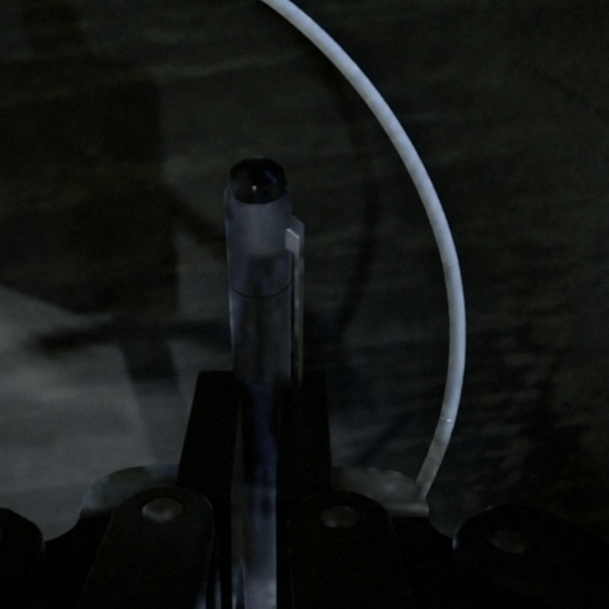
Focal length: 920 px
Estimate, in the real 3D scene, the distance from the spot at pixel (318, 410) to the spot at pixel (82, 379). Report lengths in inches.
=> Approximately 3.2 inches.
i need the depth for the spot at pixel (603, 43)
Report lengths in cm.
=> Approximately 17.7 centimeters.
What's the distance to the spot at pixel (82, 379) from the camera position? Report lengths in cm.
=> Approximately 19.8 centimeters.
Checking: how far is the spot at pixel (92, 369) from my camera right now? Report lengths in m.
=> Approximately 0.198 meters.
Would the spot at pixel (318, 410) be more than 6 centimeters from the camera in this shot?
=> Yes.
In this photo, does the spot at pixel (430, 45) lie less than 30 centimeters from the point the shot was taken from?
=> Yes.
